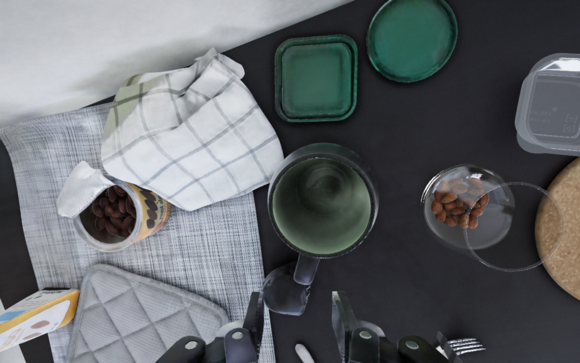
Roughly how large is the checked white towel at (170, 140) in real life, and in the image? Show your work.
Physical span ≈ 16.8 cm
Edge pixels: (102, 165), (260, 109)
Span in the image = √((260 − 102)² + (165 − 109)²) = 168 px
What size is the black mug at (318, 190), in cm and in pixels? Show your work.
Physical span ≈ 9.7 cm
Edge pixels: (302, 147), (344, 254)
Span in the image = √((344 − 302)² + (254 − 147)²) = 115 px
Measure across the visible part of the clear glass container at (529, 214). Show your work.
Physical span ≈ 7.3 cm
Edge pixels: (473, 259), (510, 174)
Span in the image = √((510 − 473)² + (259 − 174)²) = 93 px
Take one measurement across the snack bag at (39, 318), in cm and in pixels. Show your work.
Physical span ≈ 5.7 cm
Edge pixels: (30, 295), (45, 333)
Span in the image = √((45 − 30)² + (333 − 295)²) = 41 px
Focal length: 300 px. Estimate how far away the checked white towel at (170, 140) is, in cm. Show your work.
Depth = focal length × physical span ÷ span in the image = 300 × 16.8 ÷ 168 = 30.0 cm
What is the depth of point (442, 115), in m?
0.322
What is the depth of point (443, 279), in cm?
34.3
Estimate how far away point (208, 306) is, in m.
0.376
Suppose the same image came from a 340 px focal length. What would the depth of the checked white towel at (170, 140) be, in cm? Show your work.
Depth = focal length × physical span ÷ span in the image = 340 × 16.8 ÷ 168 = 34.0 cm
